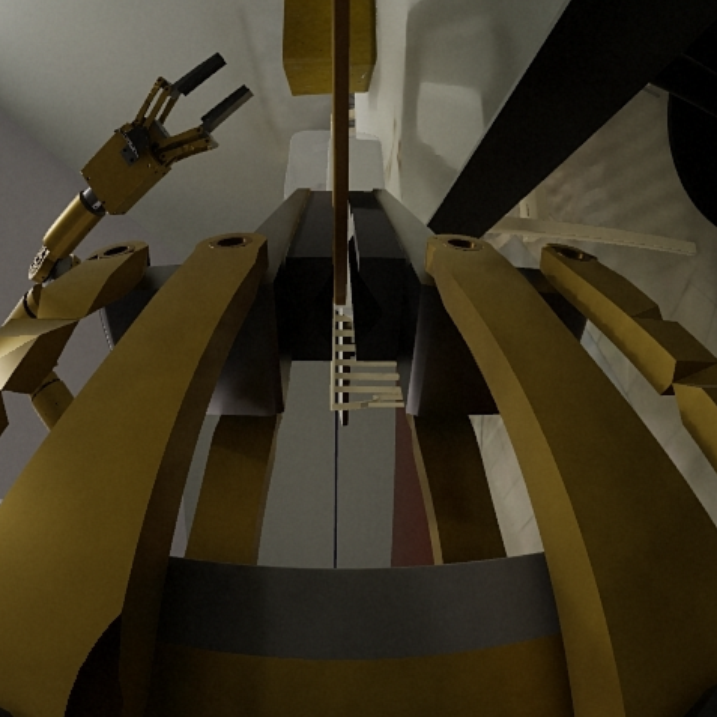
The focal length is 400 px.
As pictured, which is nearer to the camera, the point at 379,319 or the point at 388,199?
the point at 379,319

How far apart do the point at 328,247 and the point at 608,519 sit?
6.0 cm

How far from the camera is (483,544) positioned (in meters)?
0.04

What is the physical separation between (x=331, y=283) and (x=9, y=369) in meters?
0.08

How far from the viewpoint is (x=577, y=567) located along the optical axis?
15mm

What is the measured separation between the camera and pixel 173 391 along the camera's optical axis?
24 mm

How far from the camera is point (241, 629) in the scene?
0.02 metres

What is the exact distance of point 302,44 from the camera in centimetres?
33.3

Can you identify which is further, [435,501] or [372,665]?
[435,501]

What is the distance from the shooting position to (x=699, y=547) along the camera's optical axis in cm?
1.4

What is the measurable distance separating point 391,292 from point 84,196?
0.53 m

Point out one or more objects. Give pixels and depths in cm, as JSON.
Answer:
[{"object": "tissue box lid", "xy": [338, 14], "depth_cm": 6.5}, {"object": "slatted chair", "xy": [397, 390], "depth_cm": 166.3}]

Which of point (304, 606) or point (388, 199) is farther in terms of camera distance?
point (388, 199)

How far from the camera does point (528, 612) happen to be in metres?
0.02

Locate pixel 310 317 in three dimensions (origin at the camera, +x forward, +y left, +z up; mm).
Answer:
(69, 8, 7)

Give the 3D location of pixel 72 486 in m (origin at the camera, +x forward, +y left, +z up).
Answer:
(0.017, 0.015, -0.007)

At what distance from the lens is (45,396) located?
572 mm
